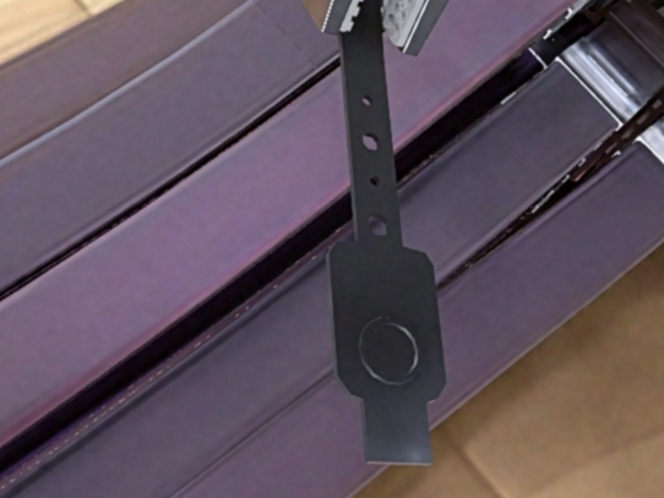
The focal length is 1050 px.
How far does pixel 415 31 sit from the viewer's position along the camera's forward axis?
0.272m

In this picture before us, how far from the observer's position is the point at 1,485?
30.7 centimetres

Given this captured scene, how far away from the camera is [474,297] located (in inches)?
14.02

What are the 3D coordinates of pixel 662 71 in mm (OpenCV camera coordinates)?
(129, -69, 409)

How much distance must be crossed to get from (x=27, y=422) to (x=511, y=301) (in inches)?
6.46

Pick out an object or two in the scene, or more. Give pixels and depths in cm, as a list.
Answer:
- purple belt (18, 339): 29.4 cm
- dark grey tag (366, 273): 24.7 cm

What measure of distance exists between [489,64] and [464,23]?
0.017m

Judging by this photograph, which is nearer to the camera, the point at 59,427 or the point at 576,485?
the point at 59,427

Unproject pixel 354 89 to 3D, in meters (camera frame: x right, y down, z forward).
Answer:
(0.006, -0.040, 0.267)

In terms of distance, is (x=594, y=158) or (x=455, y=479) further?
(x=594, y=158)

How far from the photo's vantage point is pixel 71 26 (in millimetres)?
409

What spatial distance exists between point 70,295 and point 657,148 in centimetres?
22.0

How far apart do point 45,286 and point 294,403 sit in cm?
8.4

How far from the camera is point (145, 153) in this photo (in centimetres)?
32.9

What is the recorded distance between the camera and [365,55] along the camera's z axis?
0.273 m

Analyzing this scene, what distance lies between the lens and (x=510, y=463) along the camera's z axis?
0.386 meters

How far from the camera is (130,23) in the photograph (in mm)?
406

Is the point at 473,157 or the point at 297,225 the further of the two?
the point at 473,157
